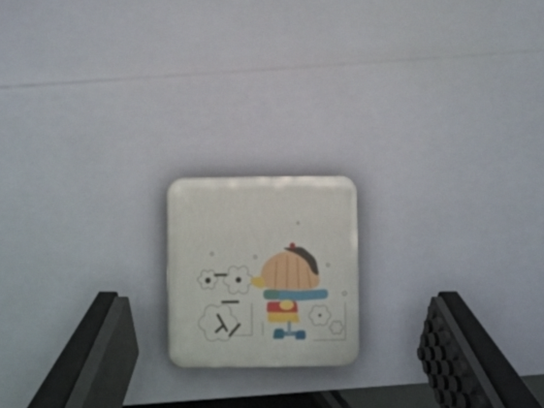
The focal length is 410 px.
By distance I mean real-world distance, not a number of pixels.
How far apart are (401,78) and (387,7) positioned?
0.02 metres

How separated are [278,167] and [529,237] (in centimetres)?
8.2

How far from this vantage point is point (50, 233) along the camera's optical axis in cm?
12.6

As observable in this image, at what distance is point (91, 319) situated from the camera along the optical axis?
91 mm

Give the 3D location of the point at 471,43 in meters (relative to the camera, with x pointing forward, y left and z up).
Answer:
(0.130, -0.063, 0.051)

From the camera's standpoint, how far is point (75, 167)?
0.412 feet

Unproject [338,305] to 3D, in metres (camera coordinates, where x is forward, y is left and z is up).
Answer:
(0.122, -0.020, -0.030)

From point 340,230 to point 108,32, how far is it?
94mm

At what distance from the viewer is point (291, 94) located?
128 millimetres

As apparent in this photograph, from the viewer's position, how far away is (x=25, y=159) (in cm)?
12.5

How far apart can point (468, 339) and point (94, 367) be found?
78 millimetres

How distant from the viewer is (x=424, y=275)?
0.13 meters

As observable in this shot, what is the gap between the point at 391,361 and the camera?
0.13 metres

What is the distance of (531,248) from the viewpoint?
0.13 meters
